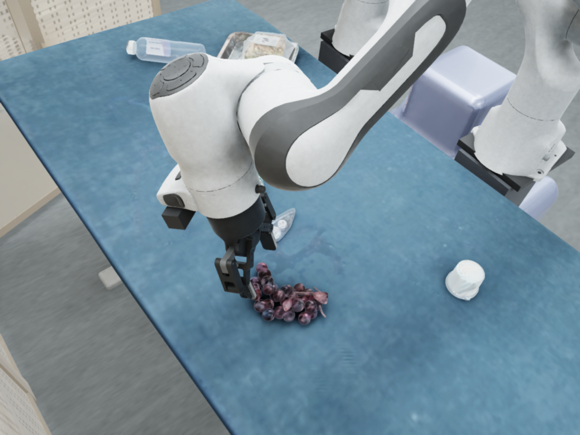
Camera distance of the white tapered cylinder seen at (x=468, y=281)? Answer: Approximately 79.8 centimeters.
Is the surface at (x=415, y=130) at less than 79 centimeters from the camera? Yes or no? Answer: No
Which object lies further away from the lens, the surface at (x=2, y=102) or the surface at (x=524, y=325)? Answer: The surface at (x=2, y=102), it's more distant.
